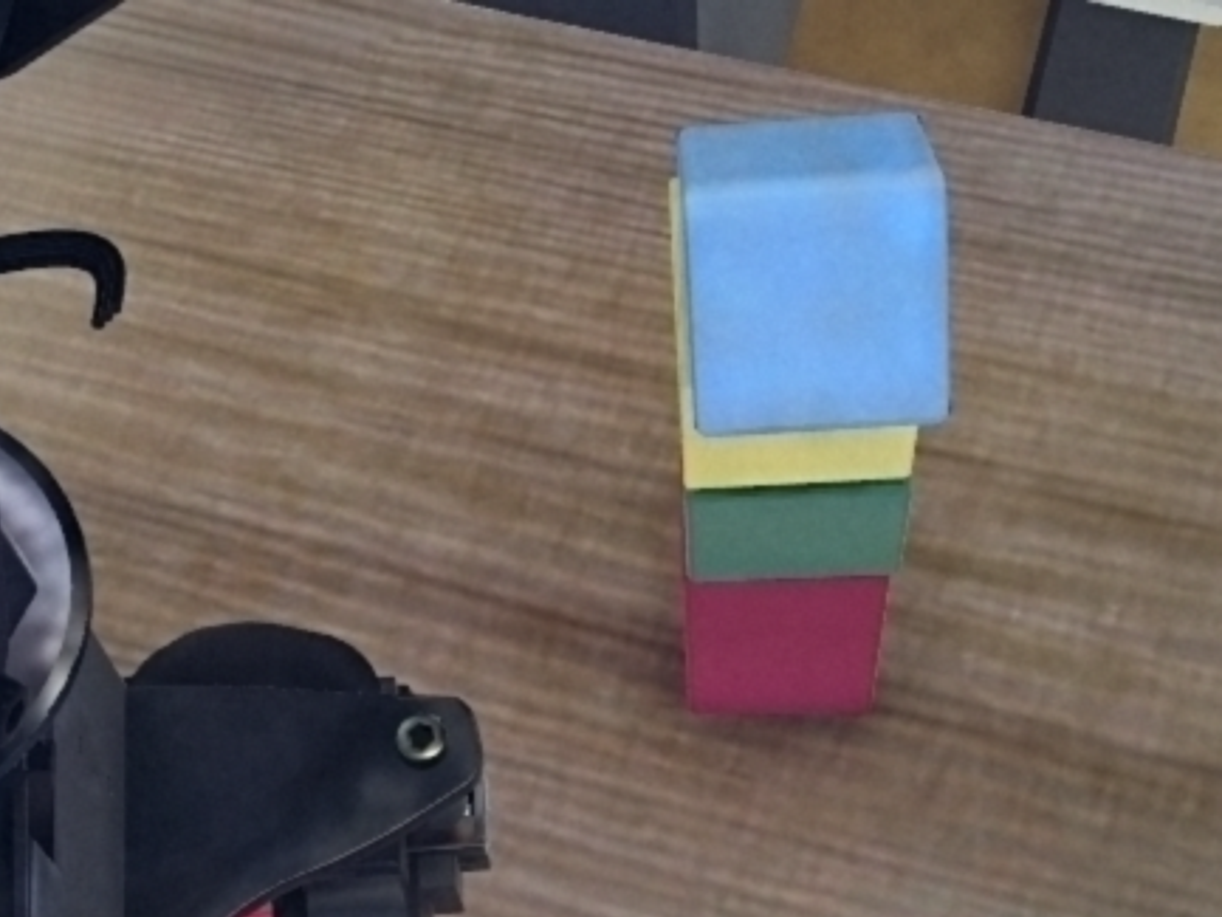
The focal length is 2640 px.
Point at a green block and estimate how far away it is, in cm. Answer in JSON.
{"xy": [754, 520], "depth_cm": 34.5}
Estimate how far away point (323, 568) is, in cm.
43.8
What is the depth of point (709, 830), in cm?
41.6
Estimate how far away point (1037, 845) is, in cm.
41.0
